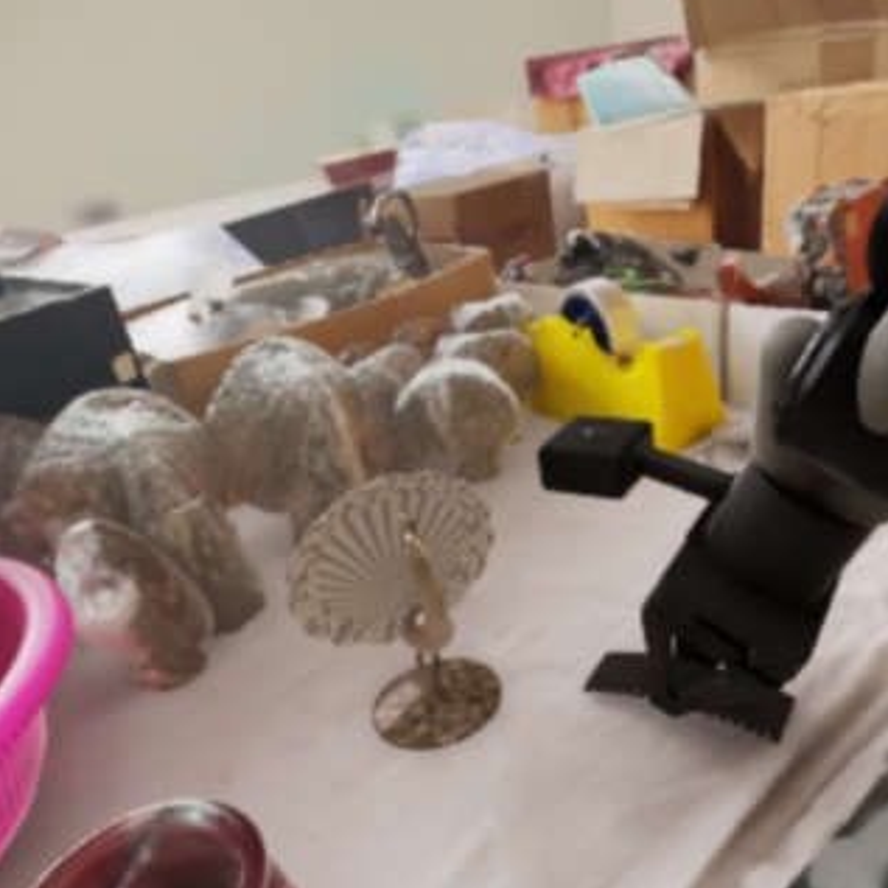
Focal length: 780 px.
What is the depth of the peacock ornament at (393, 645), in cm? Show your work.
Real size ≈ 14.1 cm
Opposite edges: (387, 476), (397, 747)
Size in pixels = sqrt((397 - 387)^2 + (747 - 476)^2) = 271 px
Depth = focal length * real size / size in pixels = 780 * 14.1 / 271 = 40.6 cm
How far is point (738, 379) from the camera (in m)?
0.716
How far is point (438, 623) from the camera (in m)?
0.366
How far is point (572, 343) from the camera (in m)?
0.706
